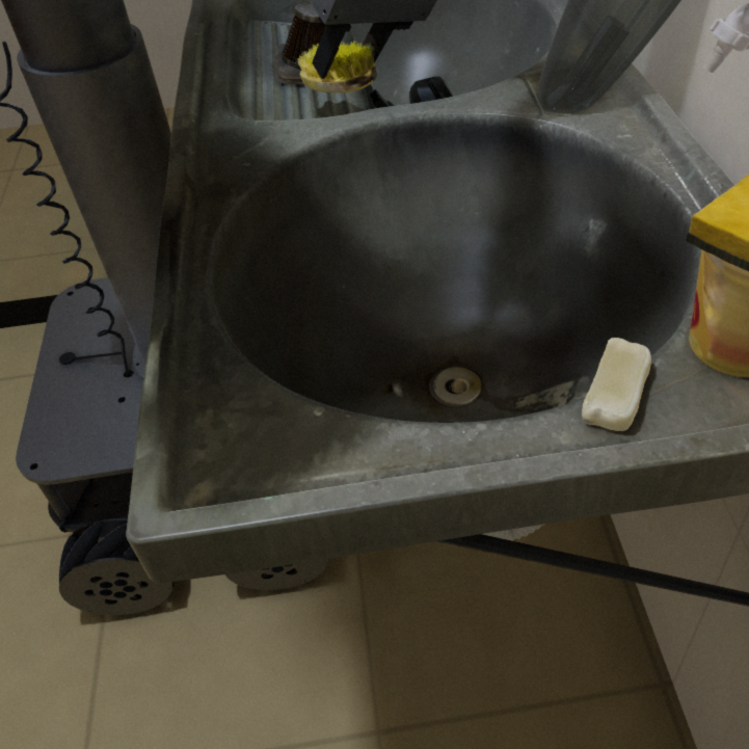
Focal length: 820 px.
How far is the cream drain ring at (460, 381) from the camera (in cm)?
95.1
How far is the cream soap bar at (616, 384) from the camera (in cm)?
62.3
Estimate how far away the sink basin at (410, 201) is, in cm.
96.9
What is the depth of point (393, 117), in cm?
96.0
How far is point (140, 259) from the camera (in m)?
1.194
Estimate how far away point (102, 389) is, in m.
1.390
